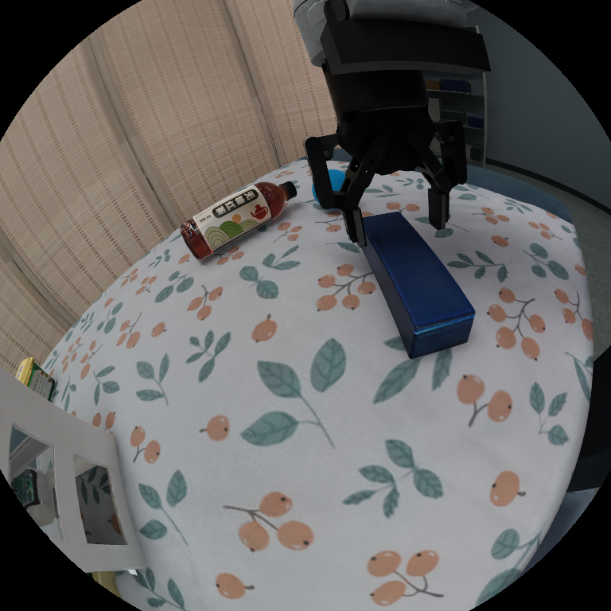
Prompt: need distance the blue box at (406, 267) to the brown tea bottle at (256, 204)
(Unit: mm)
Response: Roughly 236 mm in a straight line.

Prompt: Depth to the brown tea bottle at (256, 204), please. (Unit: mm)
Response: Close to 321 mm.

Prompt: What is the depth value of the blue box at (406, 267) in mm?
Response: Approximately 183 mm.

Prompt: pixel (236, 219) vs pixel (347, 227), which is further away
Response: The more distant is pixel (236, 219).

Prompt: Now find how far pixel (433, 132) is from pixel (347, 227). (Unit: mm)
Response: ~115 mm

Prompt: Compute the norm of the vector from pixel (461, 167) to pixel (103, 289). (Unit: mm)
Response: Somewhere around 885 mm.

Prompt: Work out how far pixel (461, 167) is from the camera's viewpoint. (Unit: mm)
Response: That's 153 mm.

